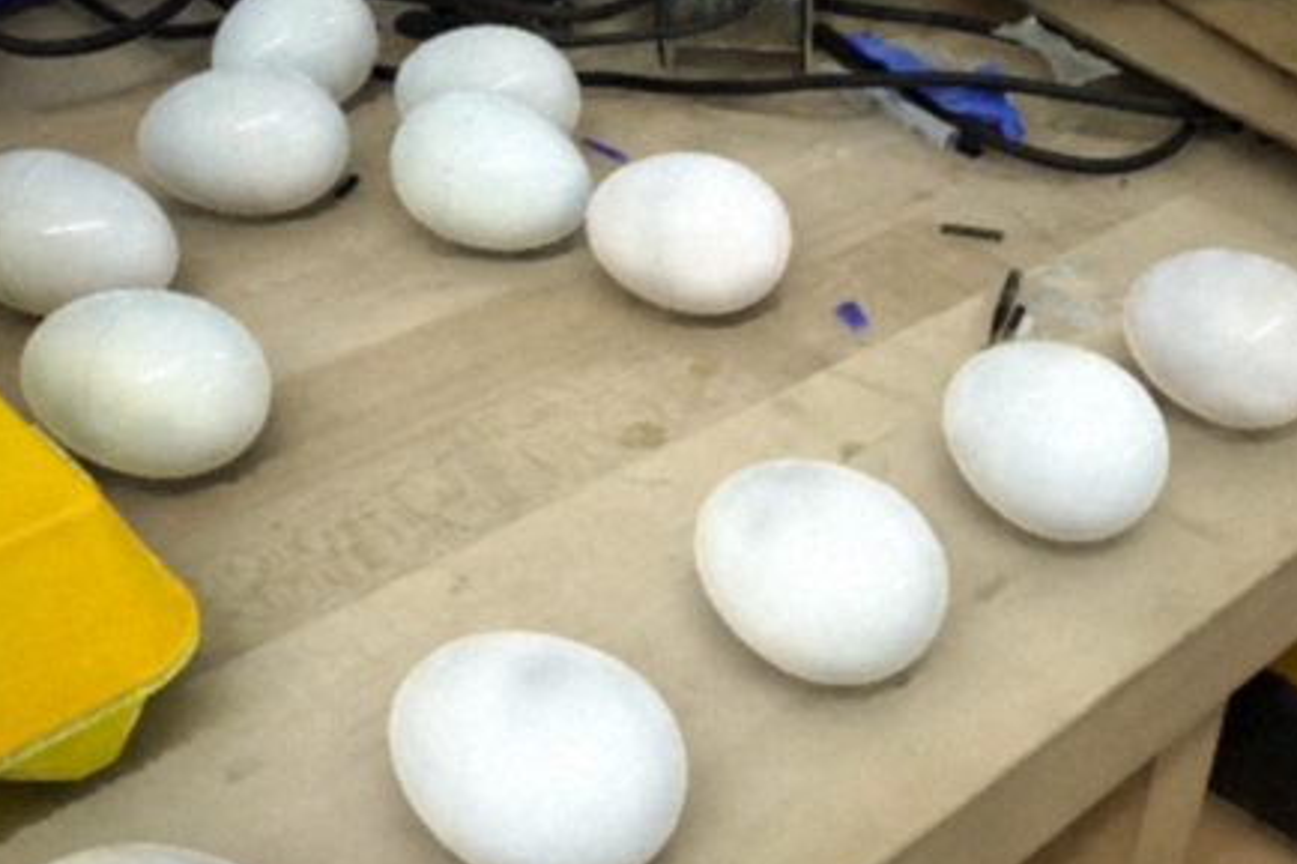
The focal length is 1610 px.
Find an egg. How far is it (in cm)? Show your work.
Pixel: (1053, 452)
Opposite edges: (976, 356), (1138, 518)
Apparent span = √((1138 − 976)² + (518 − 356)²) = 229 px
Actual span ≈ 5.6 cm
Distance from the camera = focal length × actual span ÷ apparent span = 1610 × 5.6 ÷ 229 = 39.4 cm
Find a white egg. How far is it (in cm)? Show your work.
Pixel: (509, 171)
Opposite edges: (467, 244), (514, 105)
Apparent span = √((514 − 467)² + (244 − 105)²) = 147 px
Actual span ≈ 4.4 cm
Distance from the camera = focal length × actual span ÷ apparent span = 1610 × 4.4 ÷ 147 = 48.2 cm
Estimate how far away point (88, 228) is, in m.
0.431
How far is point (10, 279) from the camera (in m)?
0.434
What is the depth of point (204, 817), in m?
0.318
